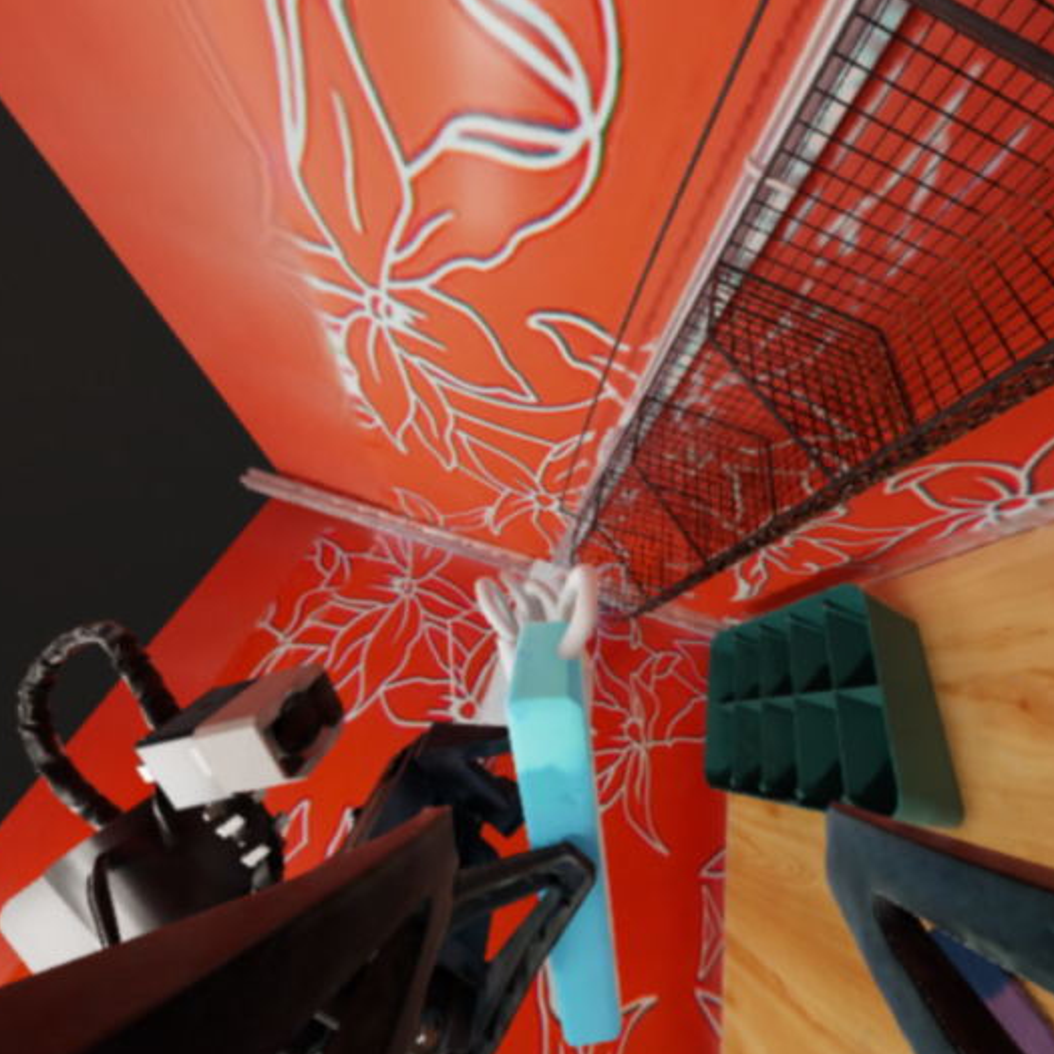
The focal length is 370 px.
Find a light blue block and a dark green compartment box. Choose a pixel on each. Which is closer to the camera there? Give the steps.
Light blue block: at (546, 652), depth ≈ 13.0 cm
Dark green compartment box: at (867, 731), depth ≈ 40.0 cm
Compare the depths: 13.0 < 40.0
Closer: light blue block
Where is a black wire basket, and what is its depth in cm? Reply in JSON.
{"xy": [1046, 71], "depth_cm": 8.6}
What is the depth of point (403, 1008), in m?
0.049
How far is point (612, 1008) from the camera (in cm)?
14.2
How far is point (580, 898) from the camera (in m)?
0.118
